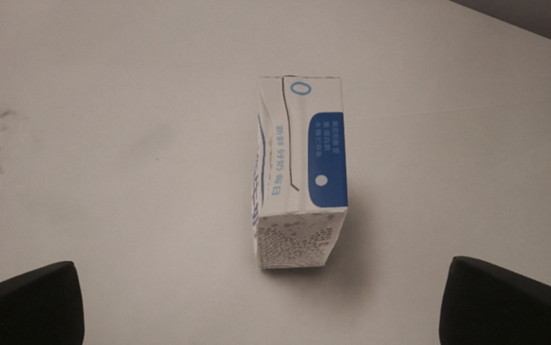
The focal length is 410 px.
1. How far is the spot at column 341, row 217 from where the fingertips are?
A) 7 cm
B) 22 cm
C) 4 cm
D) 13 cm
A
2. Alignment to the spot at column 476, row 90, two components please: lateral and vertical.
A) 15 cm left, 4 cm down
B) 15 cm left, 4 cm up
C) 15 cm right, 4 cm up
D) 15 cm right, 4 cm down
C
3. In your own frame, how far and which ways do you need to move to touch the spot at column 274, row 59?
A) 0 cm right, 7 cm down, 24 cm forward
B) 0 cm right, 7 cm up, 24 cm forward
B
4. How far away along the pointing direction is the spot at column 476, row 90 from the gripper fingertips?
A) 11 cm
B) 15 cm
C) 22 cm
C
